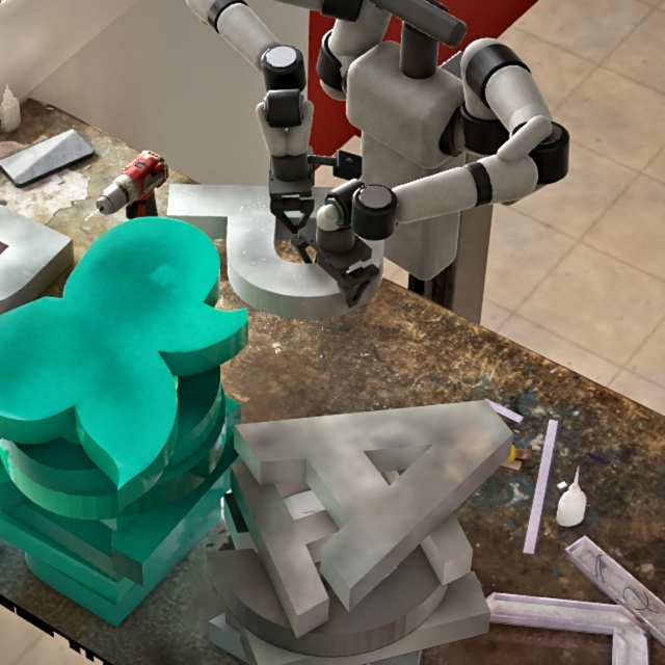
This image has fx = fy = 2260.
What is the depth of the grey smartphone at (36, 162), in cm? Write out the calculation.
Real span ≈ 16.5 cm
Edges: (5, 176), (86, 140)
Span in the image = √((86 - 5)² + (176 - 140)²) = 89 px
Depth = focal length · real span / span in the image = 2260 · 16.5 / 89 = 419.0 cm
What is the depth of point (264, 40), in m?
3.438
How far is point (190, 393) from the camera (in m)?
3.181
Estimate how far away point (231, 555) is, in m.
3.169
